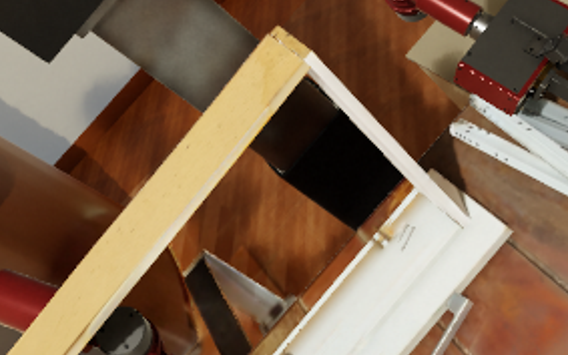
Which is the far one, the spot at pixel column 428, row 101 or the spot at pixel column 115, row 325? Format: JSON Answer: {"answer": "spot at pixel column 428, row 101"}
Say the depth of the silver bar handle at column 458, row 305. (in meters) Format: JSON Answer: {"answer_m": 0.89}
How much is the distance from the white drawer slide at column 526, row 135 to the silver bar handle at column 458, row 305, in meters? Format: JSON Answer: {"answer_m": 0.23}
